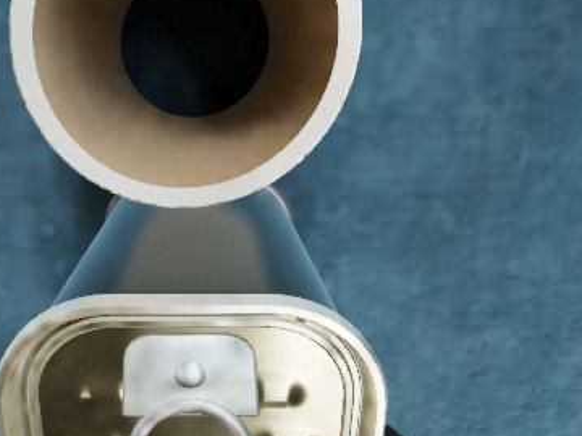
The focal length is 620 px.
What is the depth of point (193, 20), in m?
0.169
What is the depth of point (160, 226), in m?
0.119
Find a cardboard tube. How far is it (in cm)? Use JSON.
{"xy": [304, 97], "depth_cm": 9.8}
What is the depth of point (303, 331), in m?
0.084
